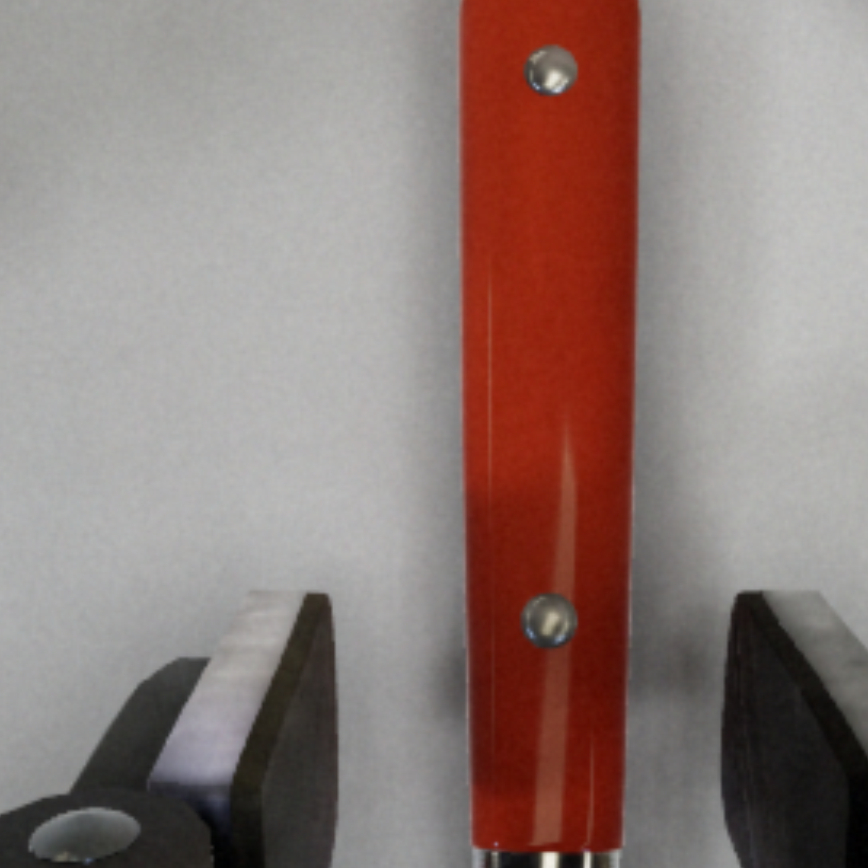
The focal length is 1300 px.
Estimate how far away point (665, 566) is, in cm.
12.5
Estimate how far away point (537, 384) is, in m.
0.115
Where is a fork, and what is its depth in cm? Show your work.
Position in the image: (585, 132)
Endpoints: (462, 532), (631, 532)
Apparent span = 631 − 462 = 169 px
Actual span ≈ 1.5 cm
Distance from the camera = focal length × actual span / apparent span = 1300 × 1.5 / 169 = 11.5 cm
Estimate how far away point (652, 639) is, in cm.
12.4
